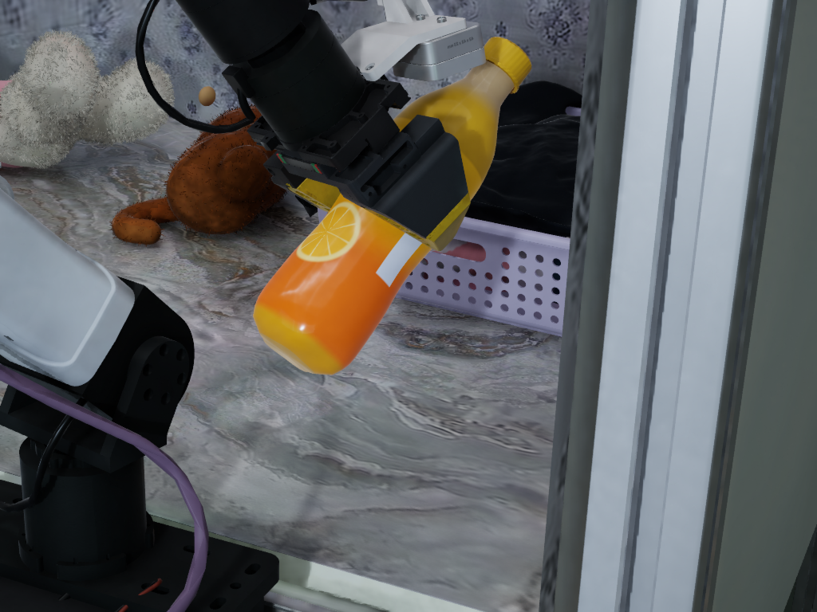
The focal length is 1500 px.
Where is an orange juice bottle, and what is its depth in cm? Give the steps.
Location: (319, 327)
Edges: (289, 256), (381, 319)
Size in pixels = √((381 − 289)² + (319 − 256)²) = 112 px
Real size ≈ 6.3 cm
Depth = focal length × real size ÷ size in pixels = 1500 × 6.3 ÷ 112 = 84.4 cm
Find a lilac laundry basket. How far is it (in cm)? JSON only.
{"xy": [522, 311], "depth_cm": 115.9}
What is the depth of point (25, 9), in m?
1.661
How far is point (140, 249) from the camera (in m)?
1.261
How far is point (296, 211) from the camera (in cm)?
136.3
